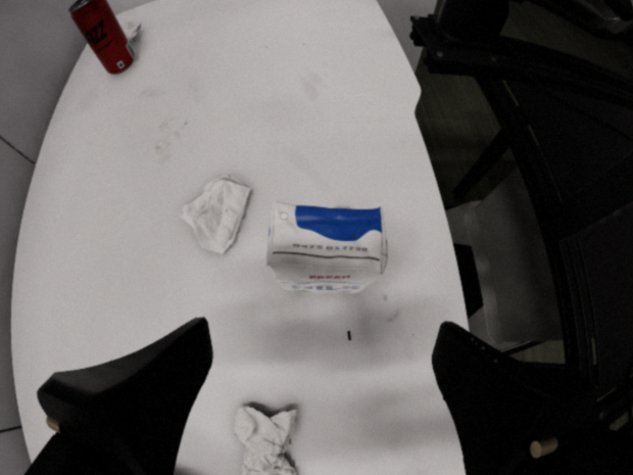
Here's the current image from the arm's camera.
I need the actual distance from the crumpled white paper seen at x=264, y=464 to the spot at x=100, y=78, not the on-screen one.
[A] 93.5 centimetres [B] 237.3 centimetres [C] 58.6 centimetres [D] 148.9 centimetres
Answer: [C]
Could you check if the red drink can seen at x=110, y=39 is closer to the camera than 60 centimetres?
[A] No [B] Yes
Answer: [B]
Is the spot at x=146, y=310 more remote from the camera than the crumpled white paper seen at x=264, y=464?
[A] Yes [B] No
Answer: [A]
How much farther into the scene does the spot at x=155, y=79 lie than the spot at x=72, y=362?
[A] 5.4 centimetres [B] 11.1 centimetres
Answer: [B]
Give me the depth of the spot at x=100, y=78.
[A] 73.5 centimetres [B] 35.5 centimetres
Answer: [B]
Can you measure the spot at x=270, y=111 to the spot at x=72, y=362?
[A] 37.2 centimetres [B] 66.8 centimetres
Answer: [A]
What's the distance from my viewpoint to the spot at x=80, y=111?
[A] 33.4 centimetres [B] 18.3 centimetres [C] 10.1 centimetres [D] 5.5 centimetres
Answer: [A]
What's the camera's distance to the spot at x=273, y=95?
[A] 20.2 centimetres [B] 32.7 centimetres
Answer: [B]
